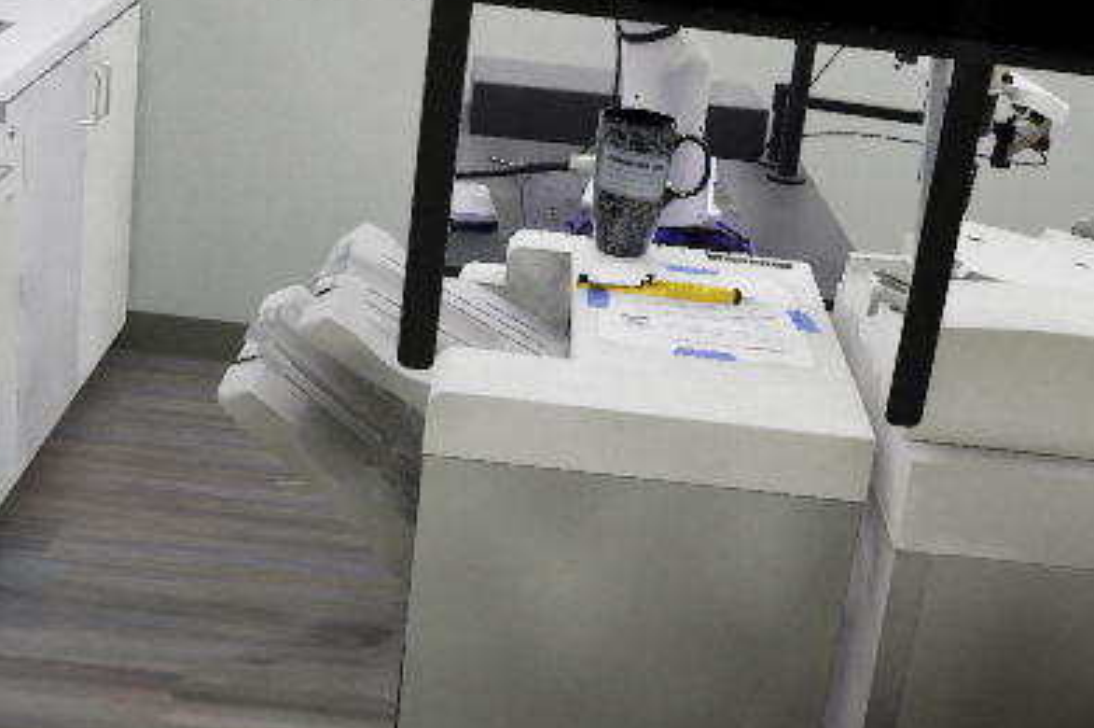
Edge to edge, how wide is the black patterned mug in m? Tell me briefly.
Best guess: 0.13m.
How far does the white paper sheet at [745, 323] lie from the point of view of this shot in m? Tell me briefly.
Close to 1.99m.
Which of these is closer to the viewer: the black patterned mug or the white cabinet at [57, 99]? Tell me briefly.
It looks like the black patterned mug is nearer.
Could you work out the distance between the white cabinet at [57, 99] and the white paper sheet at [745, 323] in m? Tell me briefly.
That's roughly 1.91m.
